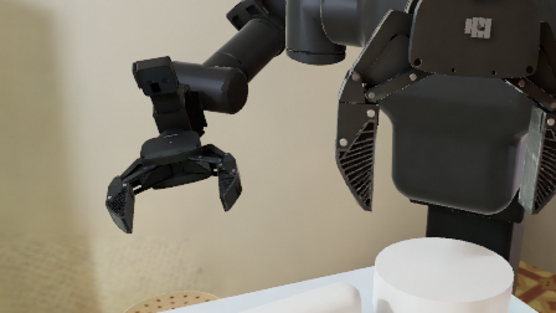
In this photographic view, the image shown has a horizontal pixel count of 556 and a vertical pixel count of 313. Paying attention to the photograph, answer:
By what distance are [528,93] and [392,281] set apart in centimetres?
14.7

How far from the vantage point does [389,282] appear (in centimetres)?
35.7

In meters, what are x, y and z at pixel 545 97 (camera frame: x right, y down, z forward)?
(0.166, -0.037, 0.326)

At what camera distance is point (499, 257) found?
0.384 metres

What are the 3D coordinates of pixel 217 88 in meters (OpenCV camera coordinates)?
(-0.084, -0.104, 0.930)

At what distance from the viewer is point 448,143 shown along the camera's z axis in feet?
2.339

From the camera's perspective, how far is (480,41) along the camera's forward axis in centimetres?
30.8

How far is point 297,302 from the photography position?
1.121ft

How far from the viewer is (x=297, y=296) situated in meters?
0.349

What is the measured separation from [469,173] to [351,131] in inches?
16.53

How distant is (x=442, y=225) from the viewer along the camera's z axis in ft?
3.007

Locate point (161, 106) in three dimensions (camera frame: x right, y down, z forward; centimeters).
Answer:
(-14.6, -6.7, 82.5)

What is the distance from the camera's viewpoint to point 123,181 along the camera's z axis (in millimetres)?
784

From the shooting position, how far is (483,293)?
0.337m
